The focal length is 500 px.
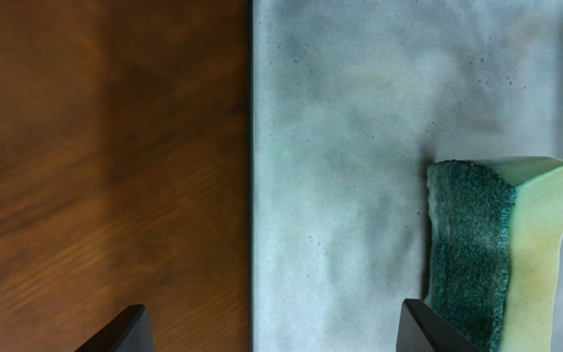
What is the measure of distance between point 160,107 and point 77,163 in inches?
1.47

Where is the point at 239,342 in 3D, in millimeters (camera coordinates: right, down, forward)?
(-17, 69, 206)

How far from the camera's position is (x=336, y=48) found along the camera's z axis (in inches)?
7.75

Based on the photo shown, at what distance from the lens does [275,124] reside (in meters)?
0.194

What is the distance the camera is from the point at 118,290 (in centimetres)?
19.3

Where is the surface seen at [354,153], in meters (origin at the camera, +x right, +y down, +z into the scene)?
(0.030, -0.009, 0.202)

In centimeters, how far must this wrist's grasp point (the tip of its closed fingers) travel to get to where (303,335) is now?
11.0

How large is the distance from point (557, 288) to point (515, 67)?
103mm

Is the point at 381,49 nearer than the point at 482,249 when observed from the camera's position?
No

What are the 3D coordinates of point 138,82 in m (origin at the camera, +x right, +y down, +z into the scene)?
(-0.054, -0.035, 0.188)

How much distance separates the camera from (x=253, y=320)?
0.160 metres

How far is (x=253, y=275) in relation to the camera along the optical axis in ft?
0.522

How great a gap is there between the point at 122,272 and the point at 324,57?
11.5 centimetres

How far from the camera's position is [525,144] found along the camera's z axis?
0.721 feet

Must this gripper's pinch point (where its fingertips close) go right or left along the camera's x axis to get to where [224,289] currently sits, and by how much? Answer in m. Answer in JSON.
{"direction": "left", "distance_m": 0.022}

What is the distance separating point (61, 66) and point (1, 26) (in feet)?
0.077

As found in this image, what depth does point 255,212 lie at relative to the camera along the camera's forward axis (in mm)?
192

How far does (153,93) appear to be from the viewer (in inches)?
7.48

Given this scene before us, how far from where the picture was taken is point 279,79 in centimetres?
19.3

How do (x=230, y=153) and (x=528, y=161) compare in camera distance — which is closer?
(x=528, y=161)

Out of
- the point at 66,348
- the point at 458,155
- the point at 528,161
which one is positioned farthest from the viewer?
the point at 458,155

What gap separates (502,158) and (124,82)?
0.141 meters

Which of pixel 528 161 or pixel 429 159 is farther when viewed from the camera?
pixel 429 159

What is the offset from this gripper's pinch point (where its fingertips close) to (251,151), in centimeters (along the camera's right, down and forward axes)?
(-0.9, -3.8, 5.7)

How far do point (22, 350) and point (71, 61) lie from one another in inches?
4.31

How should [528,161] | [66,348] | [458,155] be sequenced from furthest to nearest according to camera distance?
[458,155], [66,348], [528,161]

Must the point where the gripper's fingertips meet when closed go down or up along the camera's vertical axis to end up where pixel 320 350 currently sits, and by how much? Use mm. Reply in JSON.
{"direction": "down", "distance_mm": 41}
